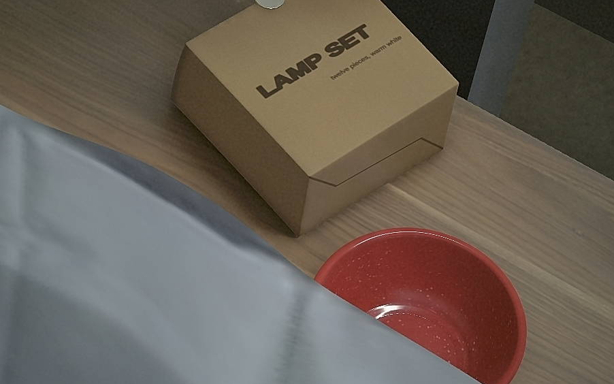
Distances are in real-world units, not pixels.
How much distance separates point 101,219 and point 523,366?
0.993 metres

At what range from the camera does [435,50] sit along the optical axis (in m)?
2.329

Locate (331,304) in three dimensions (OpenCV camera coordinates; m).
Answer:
(0.009, 0.038, 0.833)

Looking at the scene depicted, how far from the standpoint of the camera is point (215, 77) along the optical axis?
1.844 metres

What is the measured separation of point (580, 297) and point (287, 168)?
251 mm

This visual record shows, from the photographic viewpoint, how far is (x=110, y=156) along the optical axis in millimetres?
839

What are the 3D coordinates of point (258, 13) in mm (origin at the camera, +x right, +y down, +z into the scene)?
(-38, -138, 1880)

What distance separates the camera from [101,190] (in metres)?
0.860

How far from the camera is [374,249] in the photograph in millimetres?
1821

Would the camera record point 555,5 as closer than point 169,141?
No

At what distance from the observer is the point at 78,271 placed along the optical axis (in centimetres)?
91.7

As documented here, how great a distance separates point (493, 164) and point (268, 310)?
3.609ft

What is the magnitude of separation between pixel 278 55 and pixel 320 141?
0.084 m

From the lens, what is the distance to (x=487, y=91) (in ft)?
8.010

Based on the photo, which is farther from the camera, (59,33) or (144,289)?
(59,33)

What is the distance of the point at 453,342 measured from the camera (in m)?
1.835

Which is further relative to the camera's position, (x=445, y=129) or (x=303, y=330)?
(x=445, y=129)
